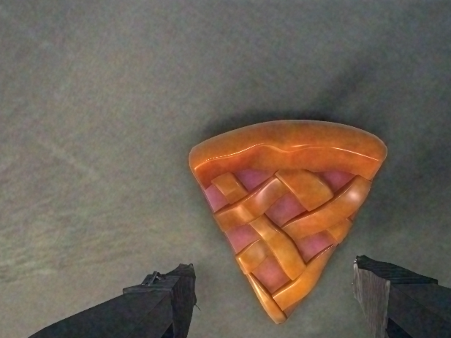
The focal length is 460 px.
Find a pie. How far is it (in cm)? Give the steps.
Pixel: (300, 164)
Edges: (228, 240), (385, 156)
Apparent size = sqrt((385 - 228)**2 + (240 - 156)**2) = 178 px
Physical size ~ 5.3 cm
Distance = focal length * physical size / apparent size = 460 * 5.3 / 178 = 13.7 cm
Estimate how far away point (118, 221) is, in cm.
16.2
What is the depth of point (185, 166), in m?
0.152
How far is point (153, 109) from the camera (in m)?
0.144
